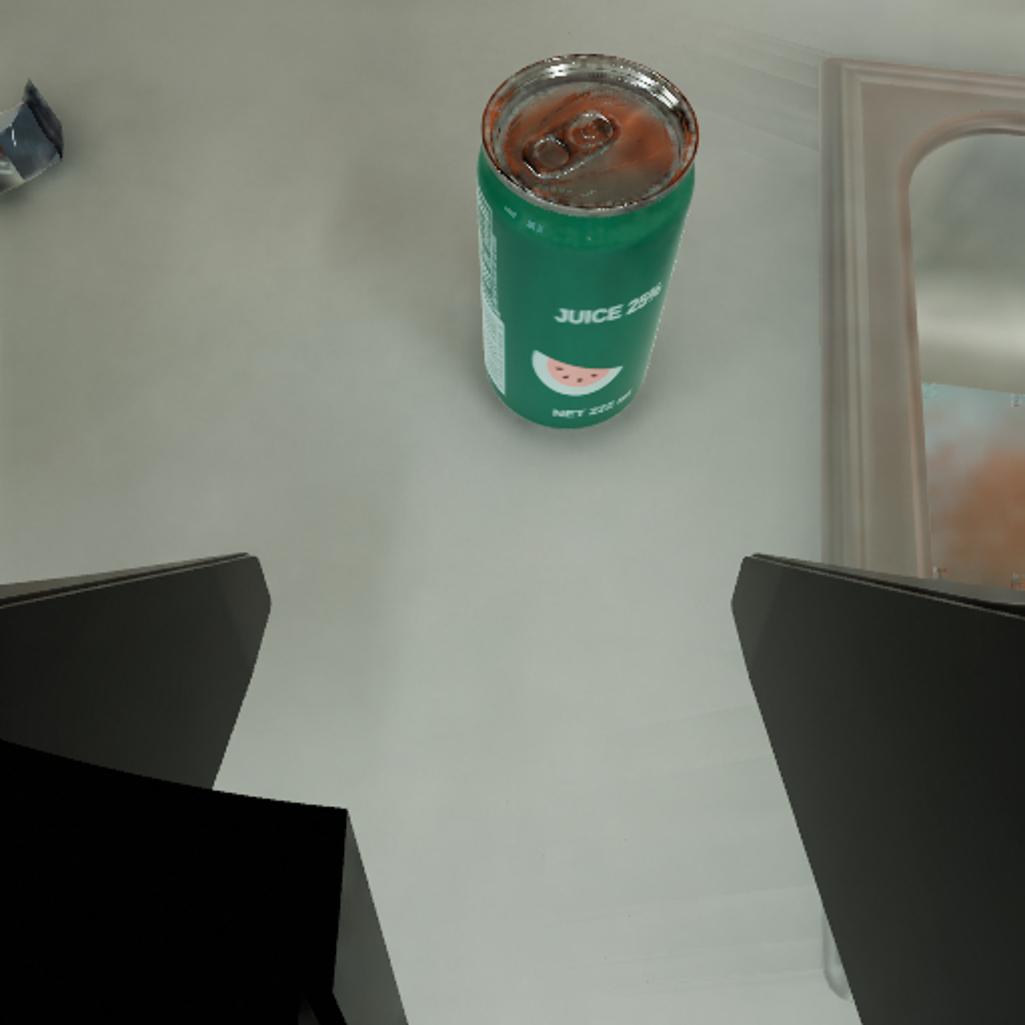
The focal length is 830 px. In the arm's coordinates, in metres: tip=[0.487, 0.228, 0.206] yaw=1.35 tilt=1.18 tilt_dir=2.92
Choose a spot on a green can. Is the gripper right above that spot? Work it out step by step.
Green can: pixel (559, 279)
Where the gripper would land: (505, 725)
Gap right in the image ≈ 0.014 m
Gap up in the image ≈ 0.098 m
Image right, in the arm's axes = (cos(yaw), sin(yaw)) = (cos(1.35), sin(1.35)) = (0.219, 0.976)
Image up, in the arm's axes = (-sin(yaw), cos(yaw)) = (-0.976, 0.219)
Move = gap right × image right + gap up × image up = 0.014 × (0.219, 0.976) + 0.098 × (-0.976, 0.219) = (-0.093, 0.035) m
Target = tip + move = (0.487, 0.228) + (-0.093, 0.035) = (0.394, 0.263) m
Distance to move = √((-0.093)² + 0.035²) = 0.099 m
Lined up (within 0.02 m)? 0.099 ≥ 0.02, so no
